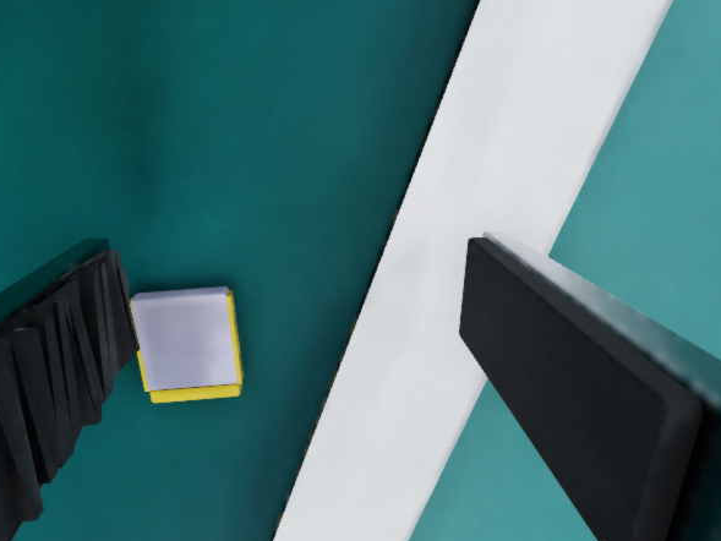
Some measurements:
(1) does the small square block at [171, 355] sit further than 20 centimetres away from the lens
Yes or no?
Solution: No
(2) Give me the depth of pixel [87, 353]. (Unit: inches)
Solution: 2.5
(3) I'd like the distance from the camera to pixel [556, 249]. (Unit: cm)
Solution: 11.7
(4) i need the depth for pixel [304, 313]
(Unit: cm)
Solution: 11.6
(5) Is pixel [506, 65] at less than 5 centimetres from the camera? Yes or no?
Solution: No
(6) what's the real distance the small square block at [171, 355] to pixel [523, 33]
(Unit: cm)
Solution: 10.3
